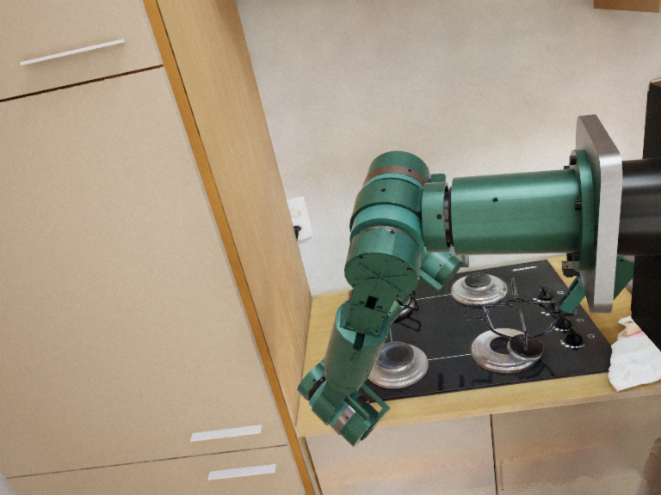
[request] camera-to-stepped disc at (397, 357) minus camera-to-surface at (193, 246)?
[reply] 27.5 centimeters
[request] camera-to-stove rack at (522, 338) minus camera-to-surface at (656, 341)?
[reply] 40.7 centimeters
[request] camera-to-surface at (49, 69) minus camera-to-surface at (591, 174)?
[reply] 24.1 centimeters
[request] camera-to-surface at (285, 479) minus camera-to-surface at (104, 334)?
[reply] 15.4 centimeters
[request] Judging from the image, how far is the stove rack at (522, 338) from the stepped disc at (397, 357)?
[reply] 25.7 centimeters
